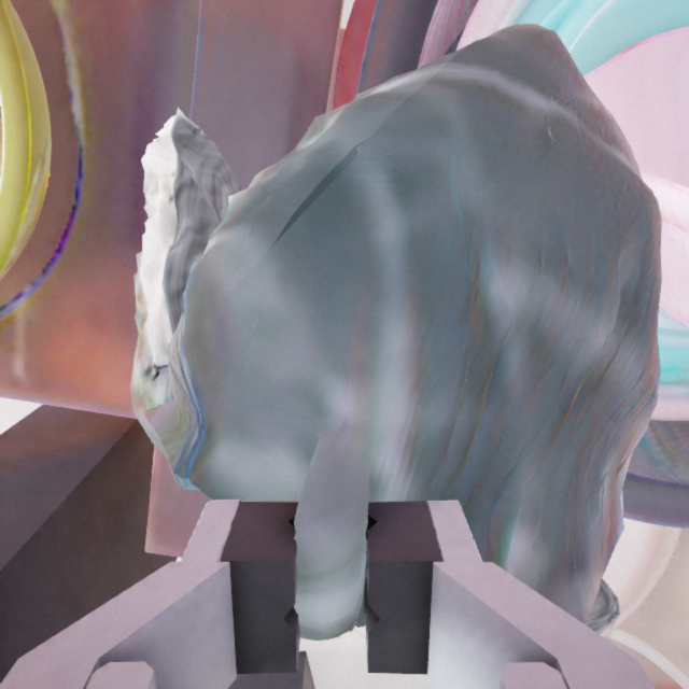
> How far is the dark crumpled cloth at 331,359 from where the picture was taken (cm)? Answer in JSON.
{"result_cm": 9.2}
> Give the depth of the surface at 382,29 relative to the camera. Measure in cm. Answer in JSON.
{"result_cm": 23.7}
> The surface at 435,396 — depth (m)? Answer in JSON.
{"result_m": 0.092}
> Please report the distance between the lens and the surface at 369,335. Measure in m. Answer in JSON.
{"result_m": 0.092}
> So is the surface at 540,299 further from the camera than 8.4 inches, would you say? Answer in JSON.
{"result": false}
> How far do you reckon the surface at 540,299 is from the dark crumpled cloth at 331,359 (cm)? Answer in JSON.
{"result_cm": 3.8}
